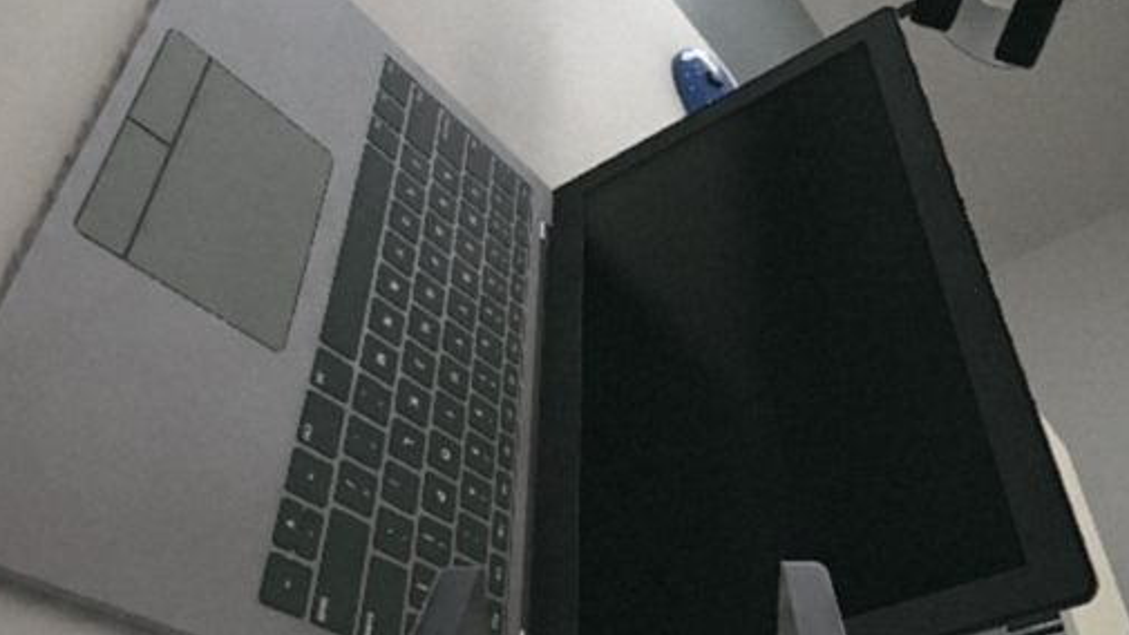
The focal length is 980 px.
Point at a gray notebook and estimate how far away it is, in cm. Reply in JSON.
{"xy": [562, 381], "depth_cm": 45.4}
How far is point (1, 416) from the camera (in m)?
0.245
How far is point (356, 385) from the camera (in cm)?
35.5
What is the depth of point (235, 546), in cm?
28.6
